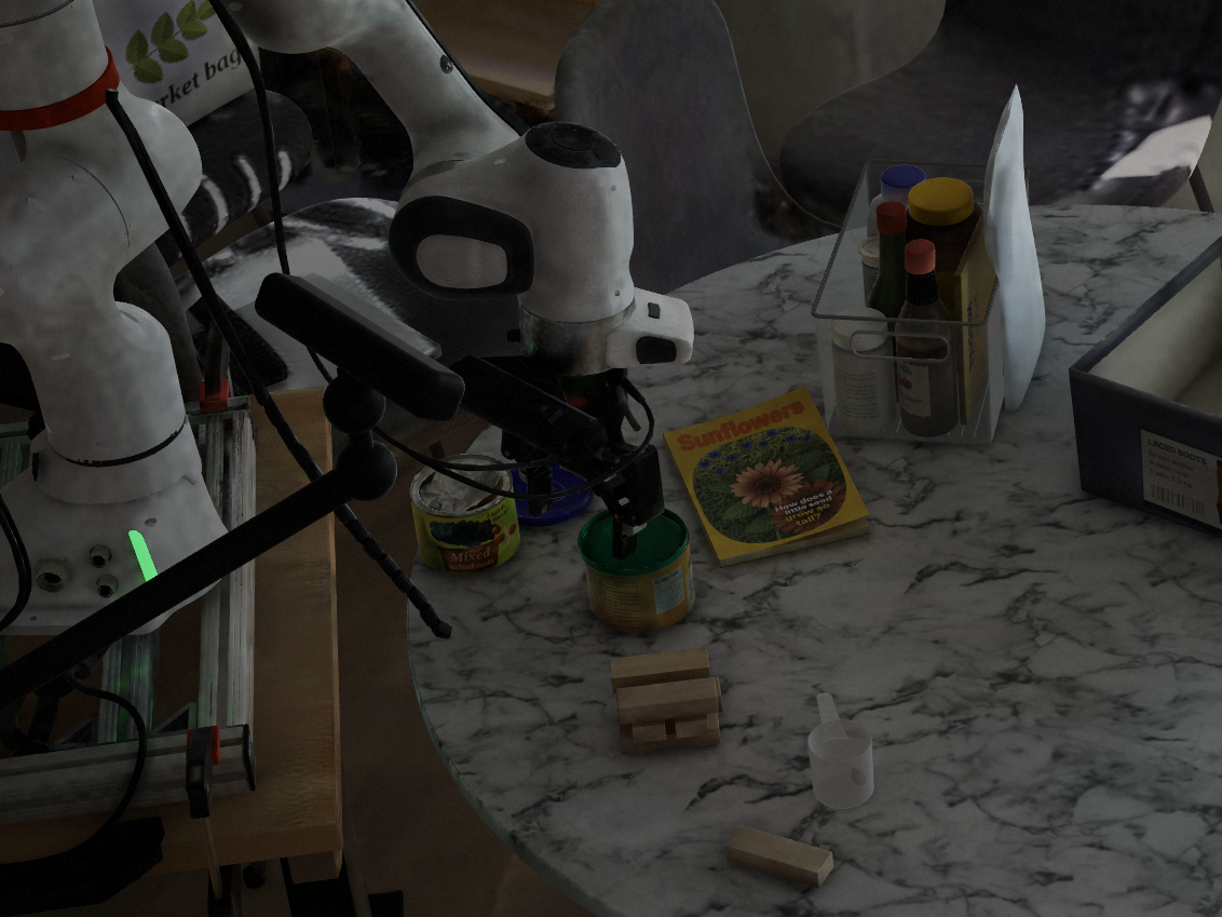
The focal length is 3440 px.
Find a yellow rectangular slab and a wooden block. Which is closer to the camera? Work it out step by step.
Yellow rectangular slab: at (750, 481), depth ~ 285.6 cm
Wooden block: at (689, 702), depth ~ 257.7 cm
Depths: 257.7 < 285.6
Closer to the camera: wooden block
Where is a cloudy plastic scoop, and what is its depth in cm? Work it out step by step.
Pixel: (840, 758)
Endpoints: (808, 752), (871, 748)
Span in pixels = sqrt((871 - 808)**2 + (752 - 748)**2) = 63 px
Real span ~ 4.6 cm
Distance = focal length * real span / span in pixels = 3440 * 4.6 / 63 = 251.2 cm
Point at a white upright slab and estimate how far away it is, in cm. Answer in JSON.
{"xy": [1029, 331], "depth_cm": 294.2}
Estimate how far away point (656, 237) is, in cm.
351.4
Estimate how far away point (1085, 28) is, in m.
3.951
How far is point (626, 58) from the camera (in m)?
3.453
